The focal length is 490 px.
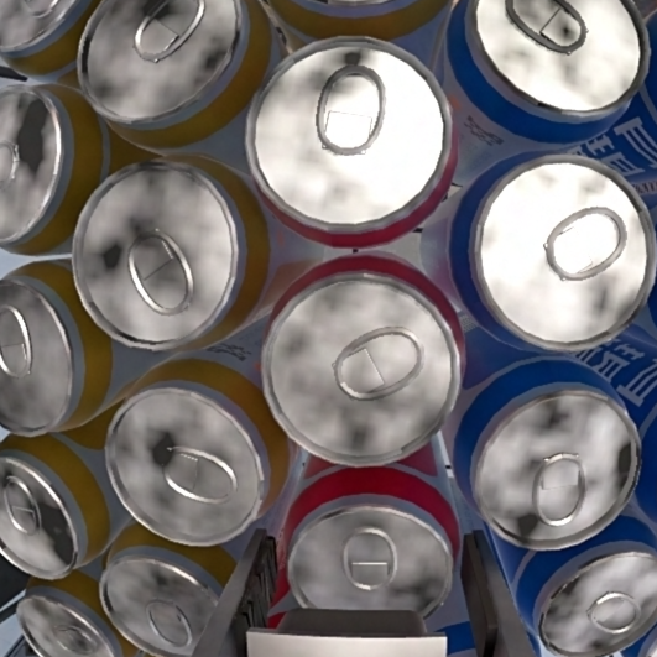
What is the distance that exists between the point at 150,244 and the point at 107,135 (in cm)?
5.3

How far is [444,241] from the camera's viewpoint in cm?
15.2

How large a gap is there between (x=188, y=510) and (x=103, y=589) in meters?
0.059

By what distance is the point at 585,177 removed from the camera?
0.119m

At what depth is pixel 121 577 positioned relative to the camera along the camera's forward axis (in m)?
0.160

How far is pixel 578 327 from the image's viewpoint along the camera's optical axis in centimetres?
12.6

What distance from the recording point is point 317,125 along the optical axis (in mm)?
124

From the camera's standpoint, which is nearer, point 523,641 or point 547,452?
point 523,641

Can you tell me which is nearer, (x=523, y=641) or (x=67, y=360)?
(x=523, y=641)

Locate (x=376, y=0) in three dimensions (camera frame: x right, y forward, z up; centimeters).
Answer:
(1.1, 11.5, 9.0)

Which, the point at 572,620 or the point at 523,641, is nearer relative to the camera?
the point at 523,641

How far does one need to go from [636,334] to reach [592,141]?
3.42 inches

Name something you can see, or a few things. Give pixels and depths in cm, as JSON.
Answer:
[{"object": "can", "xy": [573, 270], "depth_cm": 12.3}]

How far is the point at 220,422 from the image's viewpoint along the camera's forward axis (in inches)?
5.65

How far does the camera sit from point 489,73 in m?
0.119

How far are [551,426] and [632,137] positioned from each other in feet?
0.375

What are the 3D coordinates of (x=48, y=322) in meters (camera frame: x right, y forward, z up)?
(-0.093, 0.145, 0.003)

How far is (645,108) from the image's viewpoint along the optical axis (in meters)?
0.131
